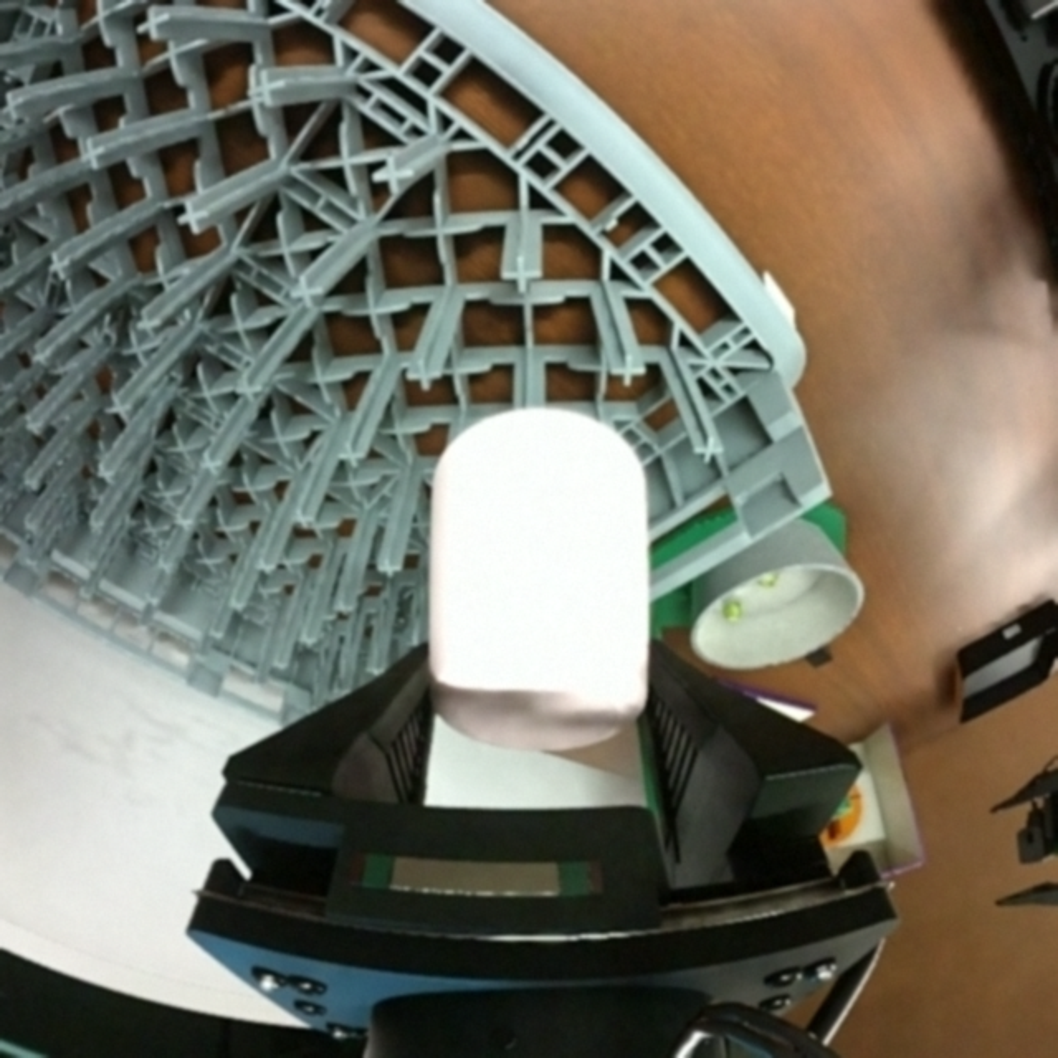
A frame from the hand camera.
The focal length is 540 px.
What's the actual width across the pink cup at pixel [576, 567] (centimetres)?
6.1

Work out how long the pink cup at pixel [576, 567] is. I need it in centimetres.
10.1

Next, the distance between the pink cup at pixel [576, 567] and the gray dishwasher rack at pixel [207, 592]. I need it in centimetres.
43.2

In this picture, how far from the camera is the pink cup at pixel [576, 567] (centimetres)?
13.2

